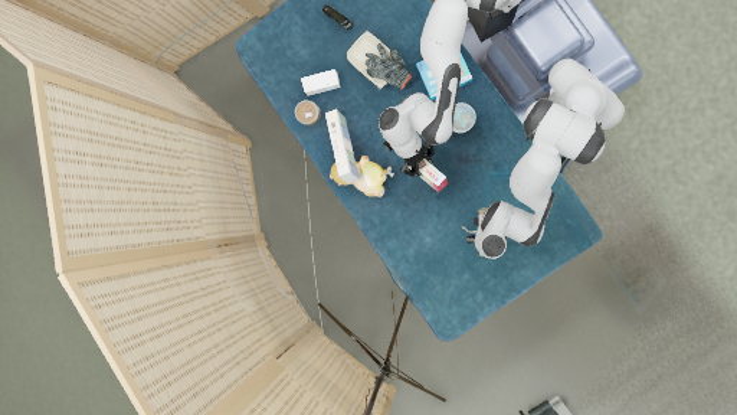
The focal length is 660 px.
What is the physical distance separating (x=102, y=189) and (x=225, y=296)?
2.355 ft

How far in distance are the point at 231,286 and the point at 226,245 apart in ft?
0.84

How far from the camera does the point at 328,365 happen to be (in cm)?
280.0

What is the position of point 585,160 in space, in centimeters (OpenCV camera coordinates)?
(55.9, -12.1, 169.5)

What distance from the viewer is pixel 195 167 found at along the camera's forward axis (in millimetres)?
2459

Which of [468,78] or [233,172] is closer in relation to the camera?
[468,78]

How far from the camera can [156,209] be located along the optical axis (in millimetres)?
2074

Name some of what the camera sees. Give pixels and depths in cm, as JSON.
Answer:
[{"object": "knit glove", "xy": [389, 72], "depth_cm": 232.2}, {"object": "light stand", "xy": [385, 368], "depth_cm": 272.1}, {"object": "yellow plush pig", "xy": [376, 173], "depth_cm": 230.2}, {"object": "white box", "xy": [330, 81], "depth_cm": 236.2}]

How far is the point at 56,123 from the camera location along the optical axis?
160.0 cm

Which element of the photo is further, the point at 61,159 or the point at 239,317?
the point at 239,317

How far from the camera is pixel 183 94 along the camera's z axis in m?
2.95

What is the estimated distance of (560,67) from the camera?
1955 millimetres

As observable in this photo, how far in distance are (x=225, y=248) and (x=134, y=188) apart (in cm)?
71.9

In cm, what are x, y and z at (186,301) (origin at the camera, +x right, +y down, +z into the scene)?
(-56.5, 29.3, 203.6)

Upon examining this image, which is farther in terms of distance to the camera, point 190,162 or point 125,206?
point 190,162

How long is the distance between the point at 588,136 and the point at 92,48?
1723 mm

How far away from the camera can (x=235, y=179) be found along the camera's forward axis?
292.0cm

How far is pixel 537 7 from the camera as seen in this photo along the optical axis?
2.33m
